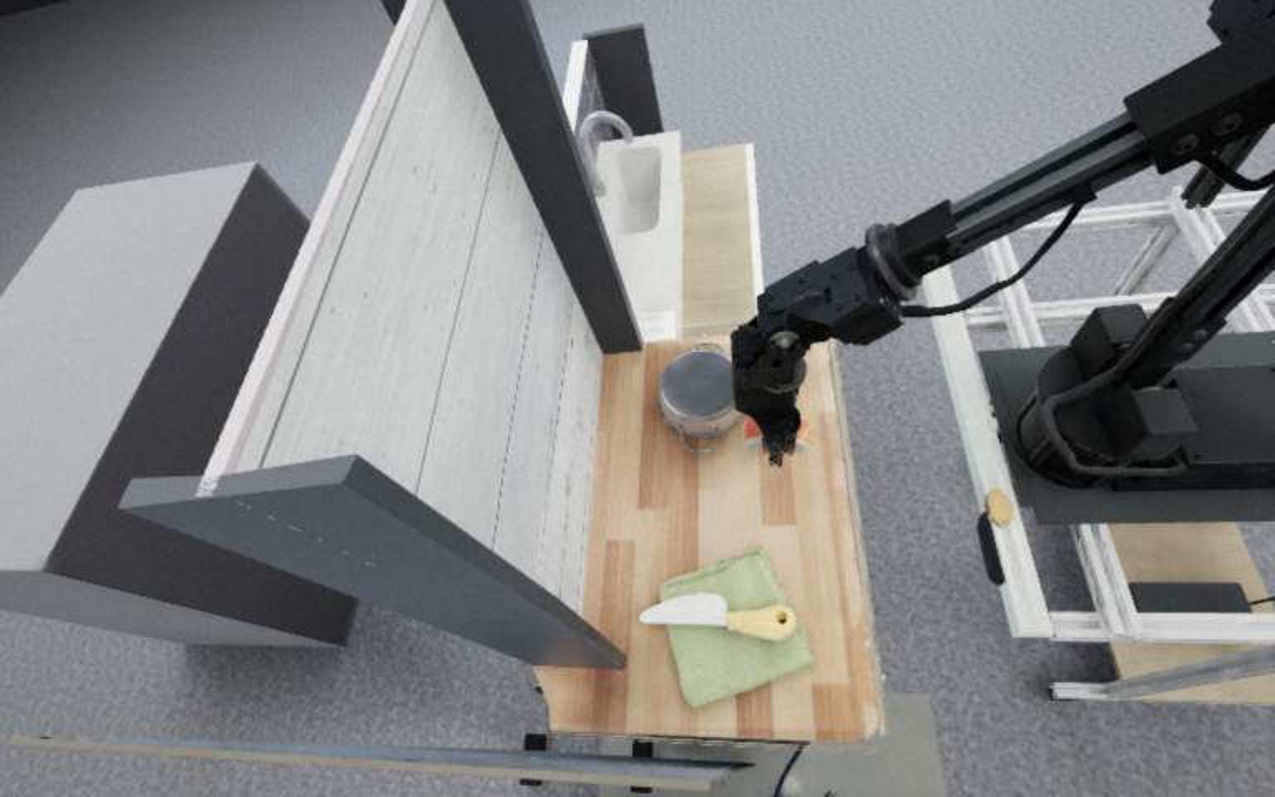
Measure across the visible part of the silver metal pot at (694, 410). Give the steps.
True size ≈ 9.5 cm
Opposite edges: (675, 357), (726, 431)
Size in pixels = √((726 − 675)² + (431 − 357)²) = 90 px
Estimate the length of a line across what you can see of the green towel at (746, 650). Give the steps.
True size ≈ 10.9 cm
Opposite edges: (677, 667), (803, 637)
Size in pixels = √((803 − 677)² + (667 − 637)²) = 130 px
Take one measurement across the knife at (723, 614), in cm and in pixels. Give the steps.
True size ≈ 12.2 cm
Opposite edges: (656, 605), (796, 624)
Size in pixels = √((796 − 656)² + (624 − 605)²) = 141 px
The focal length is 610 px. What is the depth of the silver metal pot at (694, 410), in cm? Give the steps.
Depth = focal length × true size ÷ size in pixels = 610 × 9.5 ÷ 90 = 64.4 cm
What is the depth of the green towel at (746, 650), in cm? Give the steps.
Depth = focal length × true size ÷ size in pixels = 610 × 10.9 ÷ 130 = 51.1 cm
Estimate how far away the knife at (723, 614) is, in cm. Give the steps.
Depth = focal length × true size ÷ size in pixels = 610 × 12.2 ÷ 141 = 52.8 cm
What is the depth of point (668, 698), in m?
0.519
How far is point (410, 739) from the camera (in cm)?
111.8
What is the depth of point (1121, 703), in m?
0.934
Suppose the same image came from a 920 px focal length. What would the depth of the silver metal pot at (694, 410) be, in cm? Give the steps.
Depth = focal length × true size ÷ size in pixels = 920 × 9.5 ÷ 90 = 97.1 cm
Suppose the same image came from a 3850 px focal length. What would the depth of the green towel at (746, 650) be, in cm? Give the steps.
Depth = focal length × true size ÷ size in pixels = 3850 × 10.9 ÷ 130 = 322.8 cm
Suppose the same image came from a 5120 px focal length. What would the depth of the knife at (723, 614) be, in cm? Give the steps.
Depth = focal length × true size ÷ size in pixels = 5120 × 12.2 ÷ 141 = 443.0 cm
